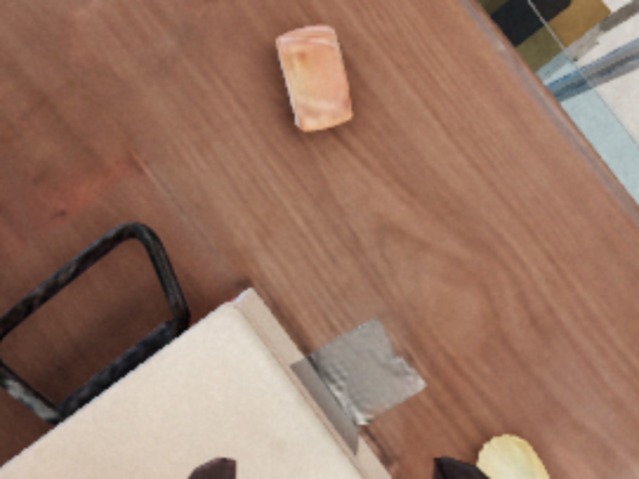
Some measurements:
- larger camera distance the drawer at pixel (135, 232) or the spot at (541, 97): The spot at (541, 97)
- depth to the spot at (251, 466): 173 millimetres
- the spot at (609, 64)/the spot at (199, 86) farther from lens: The spot at (609, 64)
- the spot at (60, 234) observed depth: 261 millimetres
